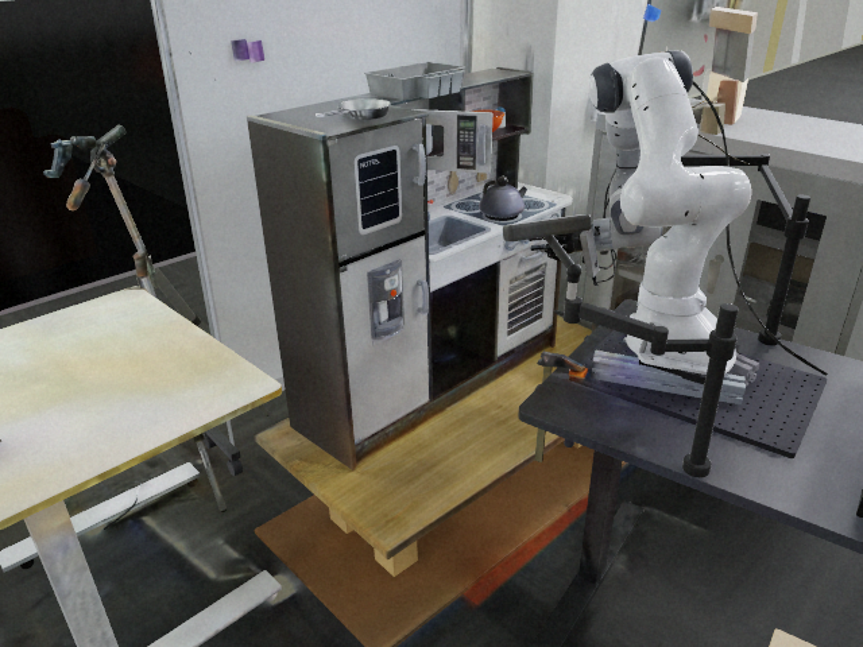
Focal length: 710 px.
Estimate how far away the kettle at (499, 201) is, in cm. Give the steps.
Real span: about 12.6 cm
Opposite edges: (481, 198), (524, 206)
Span in pixels = sqrt((524 - 481)^2 + (206 - 198)^2) = 44 px
Depth = focal length * real span / span in pixels = 710 * 12.6 / 44 = 203.3 cm
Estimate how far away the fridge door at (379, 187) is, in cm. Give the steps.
Real span: about 27.1 cm
Opposite edges: (374, 129), (384, 243)
Span in pixels = sqrt((384 - 374)^2 + (243 - 129)^2) = 114 px
Depth = focal length * real span / span in pixels = 710 * 27.1 / 114 = 168.8 cm
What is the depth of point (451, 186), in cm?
217.7
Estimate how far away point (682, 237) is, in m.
1.397
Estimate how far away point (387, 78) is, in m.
1.773
